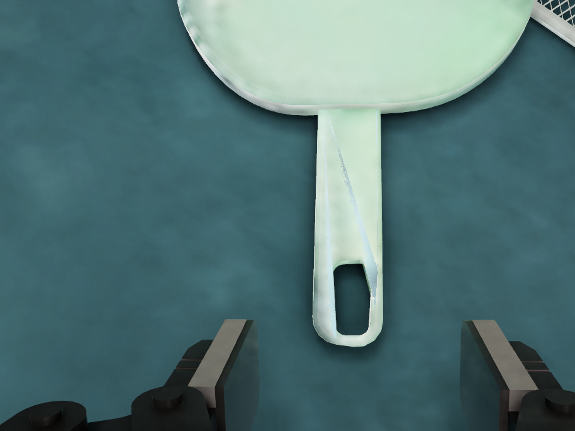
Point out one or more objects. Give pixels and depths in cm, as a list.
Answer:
- green dustpan brush (395, 28): 21.3 cm

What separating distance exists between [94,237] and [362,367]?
0.101m

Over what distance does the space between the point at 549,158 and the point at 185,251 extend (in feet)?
0.416

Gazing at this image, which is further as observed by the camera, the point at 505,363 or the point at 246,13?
the point at 246,13

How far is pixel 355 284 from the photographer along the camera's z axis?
0.214 metres

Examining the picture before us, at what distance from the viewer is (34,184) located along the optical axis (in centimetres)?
23.1

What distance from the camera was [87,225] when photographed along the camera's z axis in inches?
8.93

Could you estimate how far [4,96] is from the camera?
0.239 meters

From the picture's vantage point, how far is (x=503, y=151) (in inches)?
8.57

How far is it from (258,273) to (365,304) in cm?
3.7

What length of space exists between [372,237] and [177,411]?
11.0cm

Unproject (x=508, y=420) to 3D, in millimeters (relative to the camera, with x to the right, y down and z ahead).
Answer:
(38, 36, 113)

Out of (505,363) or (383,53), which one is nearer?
(505,363)

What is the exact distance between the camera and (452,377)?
0.206 meters

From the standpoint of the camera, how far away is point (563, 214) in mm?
212

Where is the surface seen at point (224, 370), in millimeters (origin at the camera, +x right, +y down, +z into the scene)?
(-12, 29, 123)

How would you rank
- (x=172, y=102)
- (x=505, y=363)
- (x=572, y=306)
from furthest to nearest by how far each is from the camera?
(x=172, y=102) → (x=572, y=306) → (x=505, y=363)

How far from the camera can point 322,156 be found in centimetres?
21.1
